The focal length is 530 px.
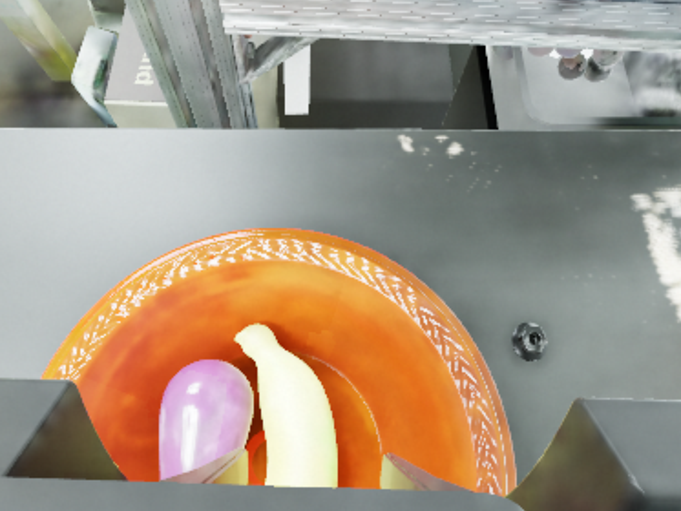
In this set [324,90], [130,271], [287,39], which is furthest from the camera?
[324,90]

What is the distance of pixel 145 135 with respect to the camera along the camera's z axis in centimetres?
28.8

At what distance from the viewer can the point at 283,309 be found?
0.775 ft

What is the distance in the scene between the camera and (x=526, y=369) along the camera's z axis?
0.835ft

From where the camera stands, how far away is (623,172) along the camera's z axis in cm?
29.4

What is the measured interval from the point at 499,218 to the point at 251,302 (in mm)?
137

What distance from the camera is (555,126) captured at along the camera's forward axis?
37.7 cm

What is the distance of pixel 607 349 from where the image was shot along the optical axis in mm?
260

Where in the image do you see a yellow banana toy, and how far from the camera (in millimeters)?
[294, 451], 207 millimeters

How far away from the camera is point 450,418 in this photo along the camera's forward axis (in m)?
0.205

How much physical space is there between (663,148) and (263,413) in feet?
0.844

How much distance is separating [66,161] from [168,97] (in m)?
0.093

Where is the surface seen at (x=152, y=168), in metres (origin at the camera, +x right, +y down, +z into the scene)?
(-0.101, -0.047, 0.281)

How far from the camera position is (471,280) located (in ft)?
0.880

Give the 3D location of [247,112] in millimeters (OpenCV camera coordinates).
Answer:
(-70, -108, 392)

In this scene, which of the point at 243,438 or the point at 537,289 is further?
the point at 537,289

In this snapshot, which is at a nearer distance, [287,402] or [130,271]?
[287,402]

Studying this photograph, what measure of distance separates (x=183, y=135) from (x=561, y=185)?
0.207 m
